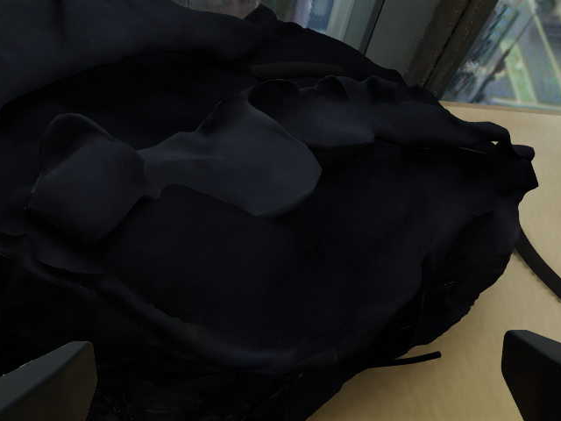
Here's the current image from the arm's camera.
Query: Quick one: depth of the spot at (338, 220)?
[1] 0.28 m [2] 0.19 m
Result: 1
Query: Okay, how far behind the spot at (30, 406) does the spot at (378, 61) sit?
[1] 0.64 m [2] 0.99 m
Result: 1
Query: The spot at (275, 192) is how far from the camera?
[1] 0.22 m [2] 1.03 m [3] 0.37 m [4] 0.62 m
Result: 1
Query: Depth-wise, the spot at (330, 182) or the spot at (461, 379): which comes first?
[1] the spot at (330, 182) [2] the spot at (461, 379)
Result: 1
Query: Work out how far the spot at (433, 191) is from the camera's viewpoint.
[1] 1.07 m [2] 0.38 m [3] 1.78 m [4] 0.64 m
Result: 2
